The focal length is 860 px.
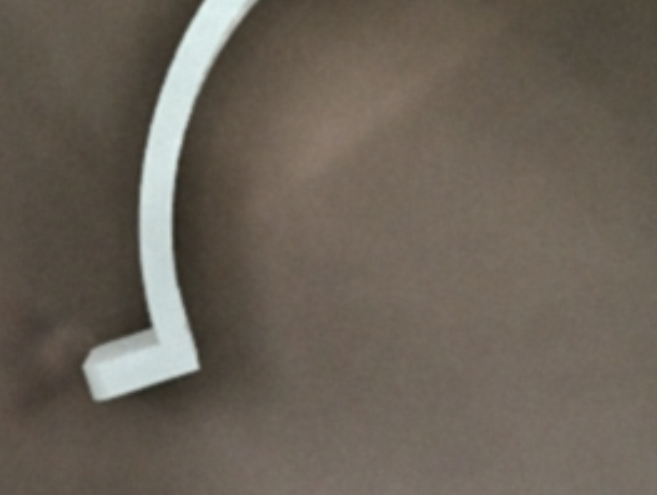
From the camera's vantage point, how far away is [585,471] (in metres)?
0.230

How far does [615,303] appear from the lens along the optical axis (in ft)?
0.749

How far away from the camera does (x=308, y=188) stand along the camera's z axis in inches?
8.35

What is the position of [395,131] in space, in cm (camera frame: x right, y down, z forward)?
(1.5, -2.7, 21.5)

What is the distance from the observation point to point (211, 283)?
0.209 metres

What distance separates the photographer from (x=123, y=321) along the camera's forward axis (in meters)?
0.205

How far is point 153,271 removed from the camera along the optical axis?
0.180m

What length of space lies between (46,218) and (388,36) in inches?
3.60

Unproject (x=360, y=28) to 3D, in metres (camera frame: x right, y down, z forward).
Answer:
(0.006, -0.050, 0.212)

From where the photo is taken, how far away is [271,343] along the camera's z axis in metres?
0.213

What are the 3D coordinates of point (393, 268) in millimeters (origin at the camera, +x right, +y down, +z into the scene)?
(15, 6, 217)

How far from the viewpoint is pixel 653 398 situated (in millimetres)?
232

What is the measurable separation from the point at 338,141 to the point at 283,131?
0.044 feet

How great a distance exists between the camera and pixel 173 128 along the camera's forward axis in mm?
179
